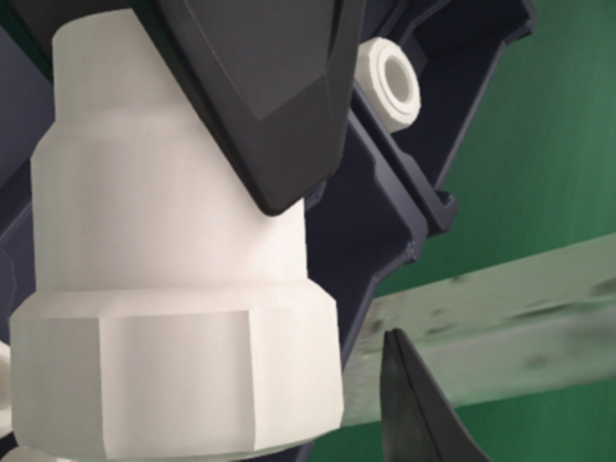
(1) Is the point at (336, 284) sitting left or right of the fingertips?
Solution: right
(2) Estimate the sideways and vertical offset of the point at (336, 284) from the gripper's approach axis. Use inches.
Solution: right by 2.7, then down by 5.7
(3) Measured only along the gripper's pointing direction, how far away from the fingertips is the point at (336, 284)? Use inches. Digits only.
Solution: 10.2
